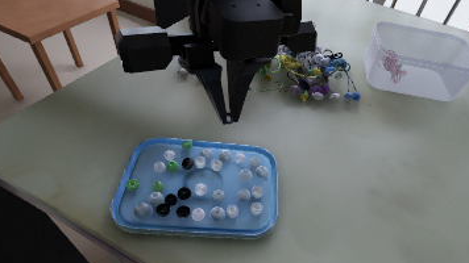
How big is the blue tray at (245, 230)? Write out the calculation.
Actual span ≈ 17.2 cm
Edges: (118, 183), (277, 192)
Span in pixels = √((277 − 118)² + (192 − 183)²) = 159 px
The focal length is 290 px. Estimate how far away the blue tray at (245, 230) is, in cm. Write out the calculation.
Depth = focal length × actual span ÷ span in pixels = 290 × 17.2 ÷ 159 = 31.4 cm
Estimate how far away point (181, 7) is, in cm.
69.1
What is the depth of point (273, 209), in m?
0.316
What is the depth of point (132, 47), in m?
0.226
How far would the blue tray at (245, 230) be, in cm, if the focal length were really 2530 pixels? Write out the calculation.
Depth = focal length × actual span ÷ span in pixels = 2530 × 17.2 ÷ 159 = 273.7 cm
